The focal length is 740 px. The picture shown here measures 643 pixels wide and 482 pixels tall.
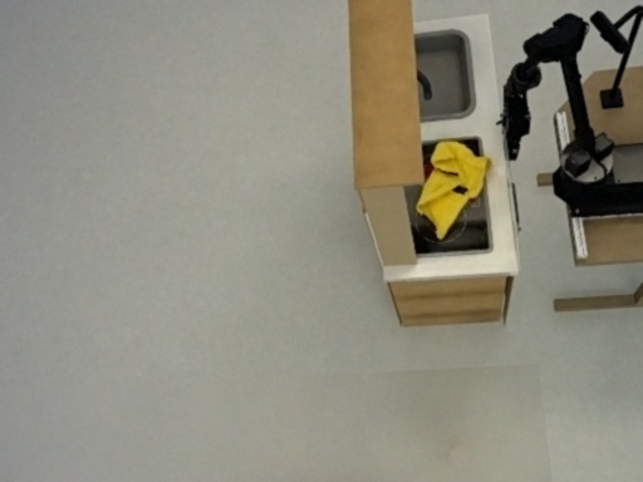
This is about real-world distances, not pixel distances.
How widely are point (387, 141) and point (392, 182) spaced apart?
2.99 inches

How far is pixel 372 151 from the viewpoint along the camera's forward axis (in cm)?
120.2

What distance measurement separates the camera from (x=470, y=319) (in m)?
2.003

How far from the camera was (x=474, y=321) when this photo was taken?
6.652 feet

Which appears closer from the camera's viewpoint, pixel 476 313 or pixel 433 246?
pixel 433 246

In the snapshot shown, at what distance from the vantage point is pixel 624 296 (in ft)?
6.448

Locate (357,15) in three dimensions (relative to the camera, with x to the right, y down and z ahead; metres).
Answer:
(0.064, -0.400, 1.305)

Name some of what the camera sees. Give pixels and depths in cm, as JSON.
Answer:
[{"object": "yellow cloth", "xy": [446, 171], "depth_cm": 160.4}]

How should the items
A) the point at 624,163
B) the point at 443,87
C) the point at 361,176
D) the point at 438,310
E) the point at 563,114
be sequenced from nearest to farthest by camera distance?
the point at 361,176
the point at 624,163
the point at 563,114
the point at 443,87
the point at 438,310

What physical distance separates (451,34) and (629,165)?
537 millimetres

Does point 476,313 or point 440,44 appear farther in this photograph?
point 476,313

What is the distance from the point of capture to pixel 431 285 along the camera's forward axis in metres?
1.721

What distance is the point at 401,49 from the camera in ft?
4.142

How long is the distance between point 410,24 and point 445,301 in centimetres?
79.2

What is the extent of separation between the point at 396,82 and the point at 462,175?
0.415 meters

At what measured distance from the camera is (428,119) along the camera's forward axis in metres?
1.687

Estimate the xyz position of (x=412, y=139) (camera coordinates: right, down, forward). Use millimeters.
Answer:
(148, -164, 1196)

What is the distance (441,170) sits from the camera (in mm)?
1606
